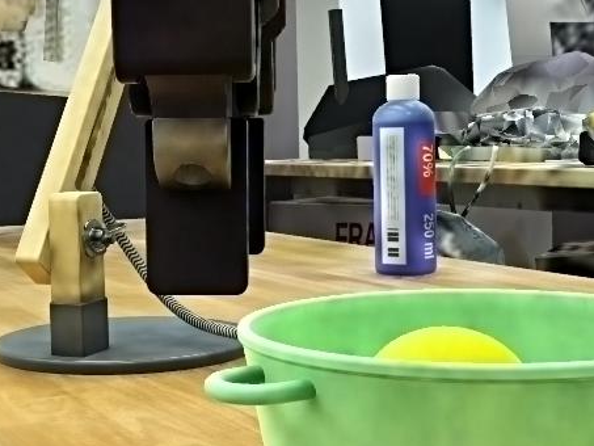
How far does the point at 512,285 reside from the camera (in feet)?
2.98

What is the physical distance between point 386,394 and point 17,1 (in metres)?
0.82

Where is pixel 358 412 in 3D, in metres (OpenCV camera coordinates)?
(0.017, 0.053, 0.336)

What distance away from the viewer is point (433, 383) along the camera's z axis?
32.4 centimetres

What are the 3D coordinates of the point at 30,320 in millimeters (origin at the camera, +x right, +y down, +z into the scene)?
(-176, 65, 771)

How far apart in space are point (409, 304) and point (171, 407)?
0.12 m

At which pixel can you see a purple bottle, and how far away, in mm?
(395, 155), 967 mm

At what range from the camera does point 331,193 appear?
226.3 centimetres

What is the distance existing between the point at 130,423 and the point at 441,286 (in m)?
0.46

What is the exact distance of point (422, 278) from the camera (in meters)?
0.96

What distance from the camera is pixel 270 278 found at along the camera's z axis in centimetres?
97.5

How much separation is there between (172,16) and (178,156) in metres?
0.03

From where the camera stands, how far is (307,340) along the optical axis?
0.44m

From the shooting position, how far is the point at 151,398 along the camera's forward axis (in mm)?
536

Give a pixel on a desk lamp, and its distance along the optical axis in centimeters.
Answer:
(160, 345), 62.9 centimeters

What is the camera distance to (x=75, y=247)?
23.42 inches
